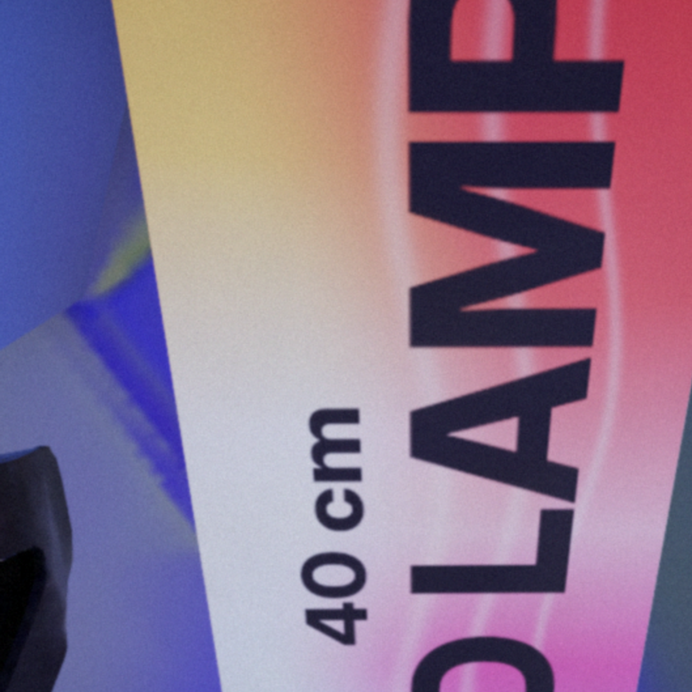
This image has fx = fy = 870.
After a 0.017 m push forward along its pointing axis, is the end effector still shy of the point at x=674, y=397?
Yes.

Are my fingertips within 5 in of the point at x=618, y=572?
Yes.

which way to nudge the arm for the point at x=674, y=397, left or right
right

